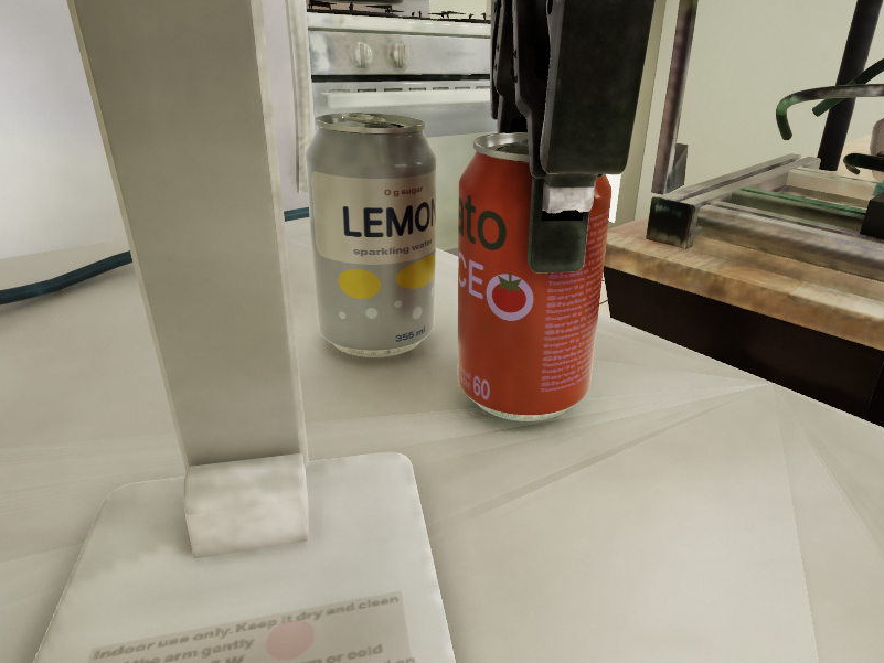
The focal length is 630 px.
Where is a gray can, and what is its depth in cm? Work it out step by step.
Position in the image: (360, 295)
Endpoints: (370, 113), (370, 357)
Size in the image = 357 − 113 = 244 px
Physical size ≈ 12.6 cm
Depth = focal length × physical size ÷ size in the image = 630 × 12.6 ÷ 244 = 32.5 cm
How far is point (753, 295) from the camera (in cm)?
48.6
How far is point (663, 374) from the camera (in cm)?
34.7
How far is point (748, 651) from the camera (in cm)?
19.1
